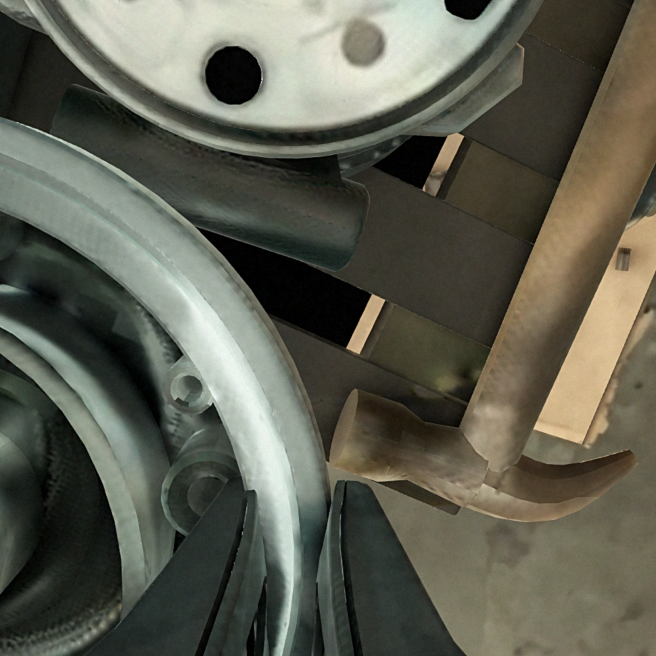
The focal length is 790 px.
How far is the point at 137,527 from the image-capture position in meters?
0.09

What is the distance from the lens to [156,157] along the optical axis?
15.7 centimetres

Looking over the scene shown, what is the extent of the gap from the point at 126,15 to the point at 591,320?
788 mm

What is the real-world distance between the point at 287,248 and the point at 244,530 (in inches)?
3.66

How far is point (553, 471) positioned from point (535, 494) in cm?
1.2

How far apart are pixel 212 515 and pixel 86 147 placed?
0.313ft

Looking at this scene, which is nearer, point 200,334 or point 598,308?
point 200,334

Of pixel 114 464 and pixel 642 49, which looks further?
pixel 642 49

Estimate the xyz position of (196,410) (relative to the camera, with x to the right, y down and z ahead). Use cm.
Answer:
(-1.5, 1.0, 9.2)

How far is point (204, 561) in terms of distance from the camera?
0.249 feet

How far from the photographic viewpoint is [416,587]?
0.07 meters

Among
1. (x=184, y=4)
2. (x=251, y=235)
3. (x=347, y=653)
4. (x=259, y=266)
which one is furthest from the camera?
(x=259, y=266)

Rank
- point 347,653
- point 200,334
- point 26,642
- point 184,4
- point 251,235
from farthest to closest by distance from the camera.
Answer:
point 251,235 → point 184,4 → point 26,642 → point 200,334 → point 347,653

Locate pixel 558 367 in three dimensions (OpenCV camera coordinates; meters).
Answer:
(0.074, 0.013, 0.254)

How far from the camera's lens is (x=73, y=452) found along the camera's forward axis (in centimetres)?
11.3

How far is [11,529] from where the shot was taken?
101 mm

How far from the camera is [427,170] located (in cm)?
27.8

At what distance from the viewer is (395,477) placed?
25.7 centimetres

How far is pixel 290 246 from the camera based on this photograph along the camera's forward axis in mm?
167

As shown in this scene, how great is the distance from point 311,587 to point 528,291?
17.6 cm

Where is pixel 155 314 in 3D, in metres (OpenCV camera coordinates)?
(-0.020, -0.001, 0.090)

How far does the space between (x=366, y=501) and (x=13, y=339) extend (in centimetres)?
4.5

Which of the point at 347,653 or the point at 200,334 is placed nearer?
the point at 347,653
